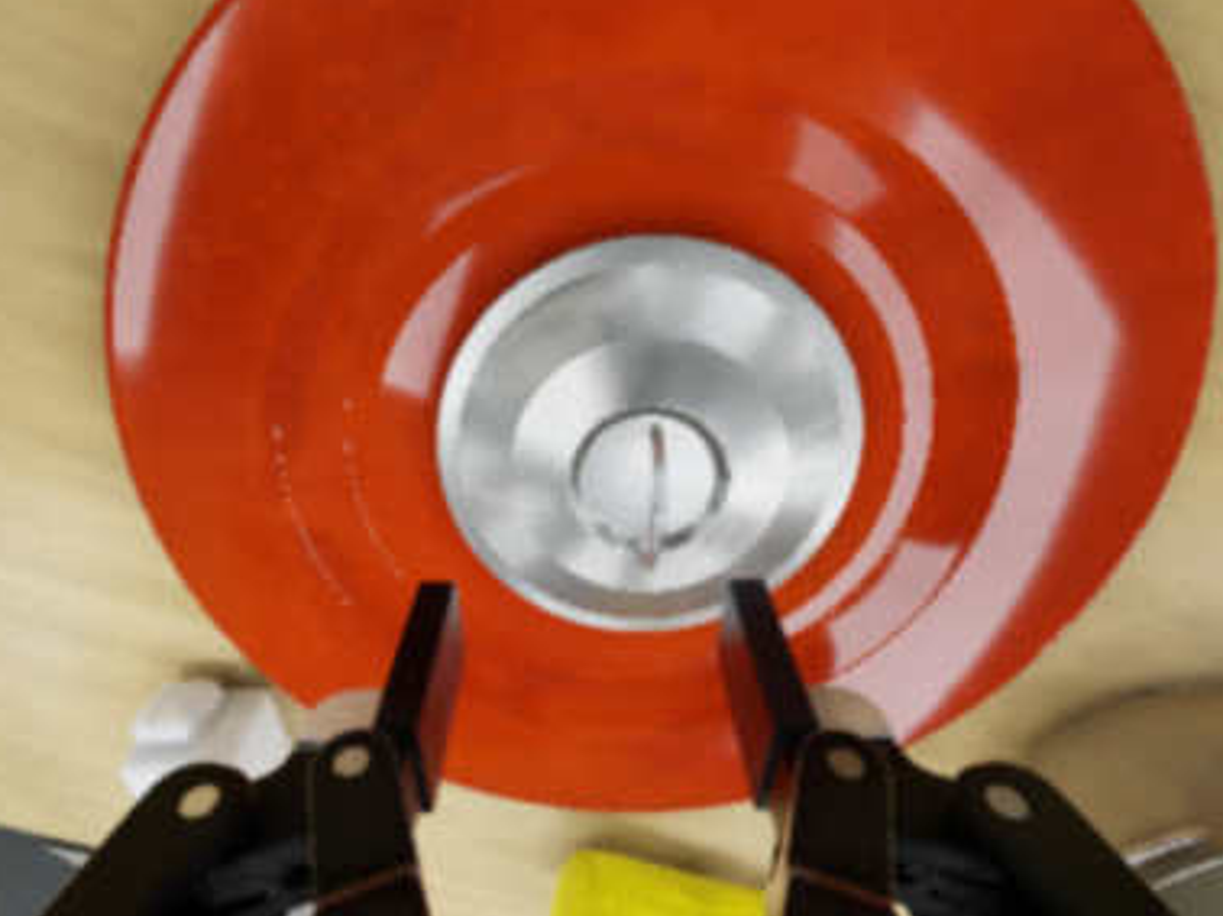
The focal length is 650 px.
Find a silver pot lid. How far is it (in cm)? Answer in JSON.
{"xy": [616, 483], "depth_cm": 16.9}
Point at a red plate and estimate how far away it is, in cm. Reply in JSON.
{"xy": [1007, 182], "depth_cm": 12.9}
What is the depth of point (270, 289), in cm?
14.4
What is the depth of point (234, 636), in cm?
19.1
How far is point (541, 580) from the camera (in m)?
0.19
